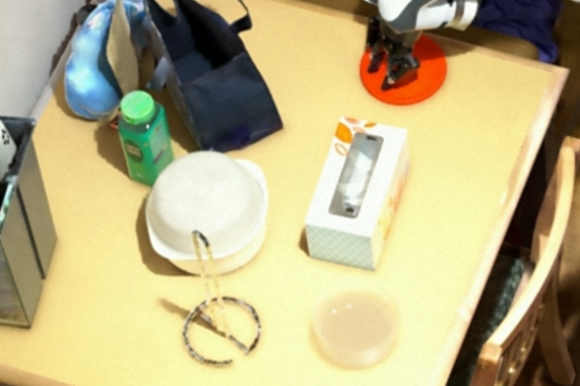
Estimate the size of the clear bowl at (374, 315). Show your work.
Actual span ≈ 15.6 cm
Edges: (356, 276), (356, 366)
Apparent span = 366 − 276 = 90 px
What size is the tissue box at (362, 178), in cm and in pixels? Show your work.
Actual span ≈ 25.6 cm
Edges: (335, 263), (380, 124)
Apparent span = √((380 − 335)² + (263 − 124)²) = 146 px
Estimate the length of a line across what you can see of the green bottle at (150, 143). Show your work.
Actual span ≈ 8.7 cm
Edges: (123, 150), (170, 139)
Apparent span = √((170 − 123)² + (150 − 139)²) = 48 px
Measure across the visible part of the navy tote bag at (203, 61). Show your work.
Actual span ≈ 17.0 cm
Edges: (151, 77), (245, 49)
Apparent span = √((245 − 151)² + (77 − 49)²) = 98 px
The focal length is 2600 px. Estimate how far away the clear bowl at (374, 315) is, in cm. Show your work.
Depth = focal length × actual span / apparent span = 2600 × 15.6 / 90 = 450.7 cm
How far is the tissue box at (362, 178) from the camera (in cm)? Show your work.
Depth = focal length × actual span / apparent span = 2600 × 25.6 / 146 = 455.9 cm
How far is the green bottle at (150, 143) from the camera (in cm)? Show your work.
Depth = focal length × actual span / apparent span = 2600 × 8.7 / 48 = 471.2 cm
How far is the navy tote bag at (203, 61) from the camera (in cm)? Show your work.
Depth = focal length × actual span / apparent span = 2600 × 17.0 / 98 = 451.0 cm
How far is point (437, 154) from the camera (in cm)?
461.5
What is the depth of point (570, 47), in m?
5.118
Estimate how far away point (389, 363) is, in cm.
440.3
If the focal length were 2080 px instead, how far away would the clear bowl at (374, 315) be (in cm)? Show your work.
Depth = focal length × actual span / apparent span = 2080 × 15.6 / 90 = 360.5 cm
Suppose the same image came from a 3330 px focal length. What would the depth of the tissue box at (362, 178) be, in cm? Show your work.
Depth = focal length × actual span / apparent span = 3330 × 25.6 / 146 = 583.9 cm
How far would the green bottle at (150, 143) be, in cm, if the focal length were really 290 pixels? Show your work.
Depth = focal length × actual span / apparent span = 290 × 8.7 / 48 = 52.6 cm
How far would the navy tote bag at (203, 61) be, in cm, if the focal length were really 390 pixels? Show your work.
Depth = focal length × actual span / apparent span = 390 × 17.0 / 98 = 67.7 cm
